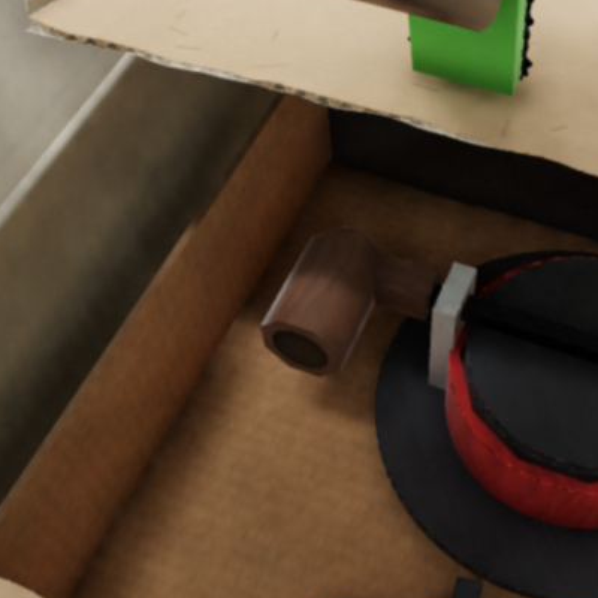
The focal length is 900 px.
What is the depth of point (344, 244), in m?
0.257
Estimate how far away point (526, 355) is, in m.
0.254
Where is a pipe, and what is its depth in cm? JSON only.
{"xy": [353, 262], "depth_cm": 25.4}
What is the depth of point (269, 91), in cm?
33.7
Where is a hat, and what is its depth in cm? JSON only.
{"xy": [549, 480], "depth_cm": 24.0}
